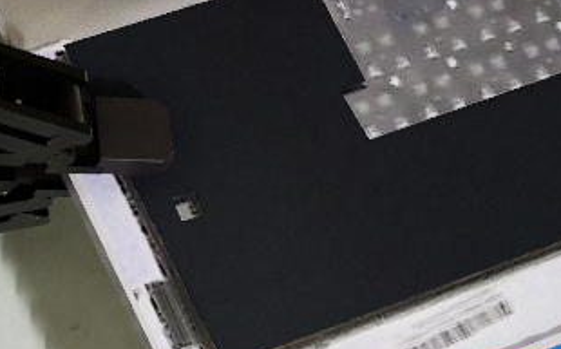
the depth at the spot at pixel (312, 297)? A rough figure will do. Spell it out.

Fifty-four centimetres

Compute the depth of the spot at pixel (402, 282) in camera coordinates. A rough figure will do. Spell it out.

Fifty-five centimetres

I want to know how far the spot at pixel (312, 297) is from the spot at pixel (127, 67). A rough figure will do. Spell it out.

Eight centimetres

What's the distance to the spot at pixel (290, 156) from the camera position? A rough figure will do. Spell it out.

Fifty-six centimetres

Given 80 centimetres, is the spot at pixel (62, 109) nearer the camera than that? Reply YES or NO.

YES

So how far away from us is the spot at pixel (382, 176) in this picture? A rough figure will do. Spell it out.

Fifty-six centimetres

Compute the depth of the spot at pixel (149, 169) in camera coordinates. A rough figure will do. Spell it out.

Fifty-four centimetres

What distance separates the spot at pixel (127, 67) from the camera? A rough figure will do. Spell it out.

Fifty-six centimetres

